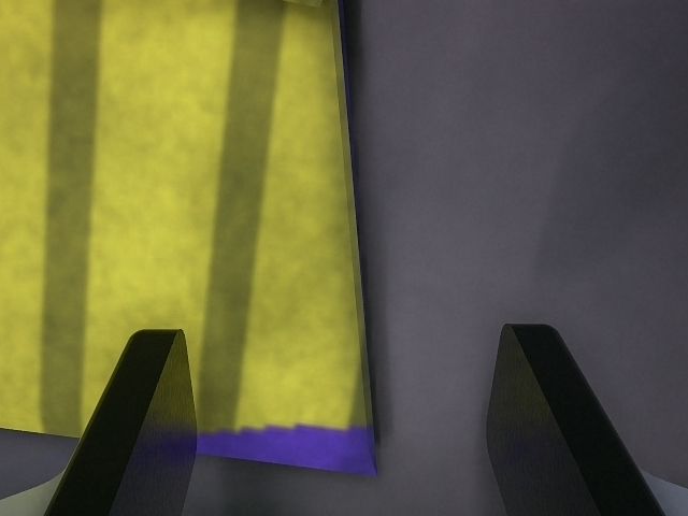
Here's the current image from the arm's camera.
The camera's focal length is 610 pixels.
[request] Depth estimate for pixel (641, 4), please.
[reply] 9.7 cm
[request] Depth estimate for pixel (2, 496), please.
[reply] 11.4 cm
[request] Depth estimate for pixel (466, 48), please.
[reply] 9.8 cm
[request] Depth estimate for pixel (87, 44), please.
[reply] 8.7 cm
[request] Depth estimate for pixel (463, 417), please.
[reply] 11.3 cm
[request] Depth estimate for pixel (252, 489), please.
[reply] 11.5 cm
